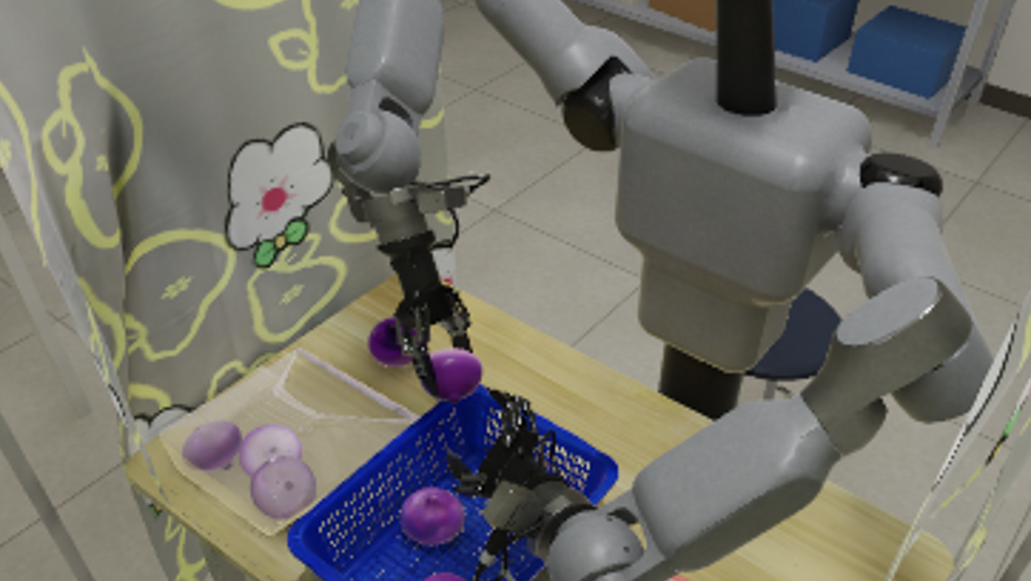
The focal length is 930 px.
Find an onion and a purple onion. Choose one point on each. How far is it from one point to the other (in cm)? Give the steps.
Onion: pixel (431, 505), depth ≈ 116.9 cm
Purple onion: pixel (454, 374), depth ≈ 113.2 cm
Gap across the image ≈ 16.7 cm
Depth gap = 116.9 - 113.2 = 3.7 cm
Straight-line distance = √(gap across the image² + depth gap²) = √(16.7² + 3.7²) = 17.1 cm
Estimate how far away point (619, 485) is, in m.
1.290
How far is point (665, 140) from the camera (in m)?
1.151
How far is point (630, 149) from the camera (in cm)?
119.2
